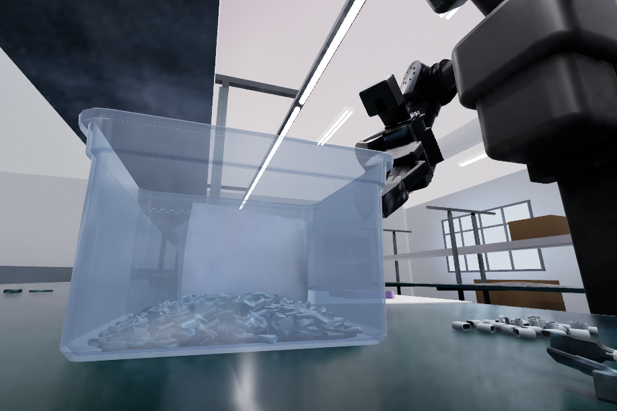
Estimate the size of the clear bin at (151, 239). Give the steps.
True span: about 17.4 cm
Opposite edges: (78, 234), (384, 259)
Span in the image = sqrt((384 - 78)^2 + (259 - 234)^2) = 307 px
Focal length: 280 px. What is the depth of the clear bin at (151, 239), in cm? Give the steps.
Distance = focal length * true span / span in the image = 280 * 17.4 / 307 = 15.9 cm
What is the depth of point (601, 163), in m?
0.542
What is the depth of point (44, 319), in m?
0.259
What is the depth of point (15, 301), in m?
0.429
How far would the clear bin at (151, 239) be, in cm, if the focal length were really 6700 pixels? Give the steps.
Distance = focal length * true span / span in the image = 6700 * 17.4 / 307 = 379.7 cm
